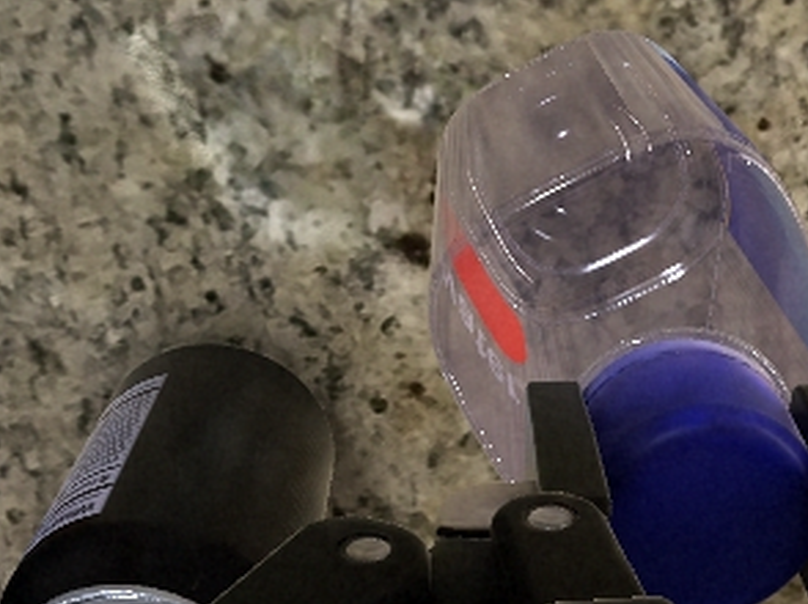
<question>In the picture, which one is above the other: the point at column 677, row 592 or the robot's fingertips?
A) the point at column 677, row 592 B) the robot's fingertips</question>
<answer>B</answer>
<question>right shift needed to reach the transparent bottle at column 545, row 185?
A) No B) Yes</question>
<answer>A</answer>
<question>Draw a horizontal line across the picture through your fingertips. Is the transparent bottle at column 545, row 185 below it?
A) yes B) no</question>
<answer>B</answer>
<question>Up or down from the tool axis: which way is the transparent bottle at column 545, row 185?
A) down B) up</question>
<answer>B</answer>
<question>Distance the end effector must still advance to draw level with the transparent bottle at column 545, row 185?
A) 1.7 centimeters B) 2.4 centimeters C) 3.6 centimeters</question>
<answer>C</answer>
